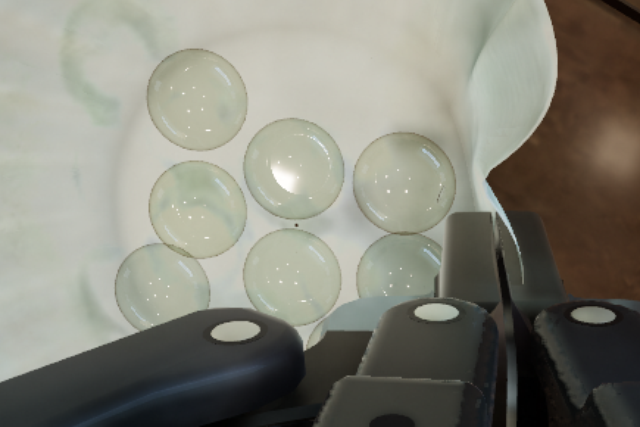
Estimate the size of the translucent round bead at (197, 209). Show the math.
Real size: about 1.8 cm
Edge pixels: (162, 173), (233, 245)
Apparent size = sqrt((233 - 162)^2 + (245 - 173)^2) = 101 px
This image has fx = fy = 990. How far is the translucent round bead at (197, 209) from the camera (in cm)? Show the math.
Distance = focal length * real size / apparent size = 990 * 1.8 / 101 = 17.6 cm
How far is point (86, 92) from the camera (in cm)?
17.6
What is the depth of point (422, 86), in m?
0.172
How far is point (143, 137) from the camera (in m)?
0.184
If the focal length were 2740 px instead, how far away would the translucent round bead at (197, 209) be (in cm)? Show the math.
Distance = focal length * real size / apparent size = 2740 * 1.8 / 101 = 48.8 cm
